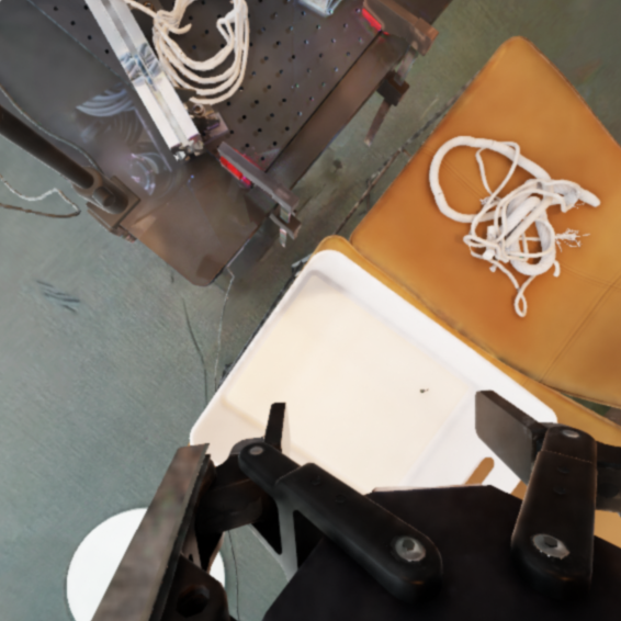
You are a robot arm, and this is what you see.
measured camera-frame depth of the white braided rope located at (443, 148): 22.2 inches
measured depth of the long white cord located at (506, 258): 21.8 inches
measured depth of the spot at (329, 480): 3.2 inches
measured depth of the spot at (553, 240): 22.6 inches
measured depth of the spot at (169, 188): 16.8 inches
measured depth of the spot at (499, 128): 23.2 inches
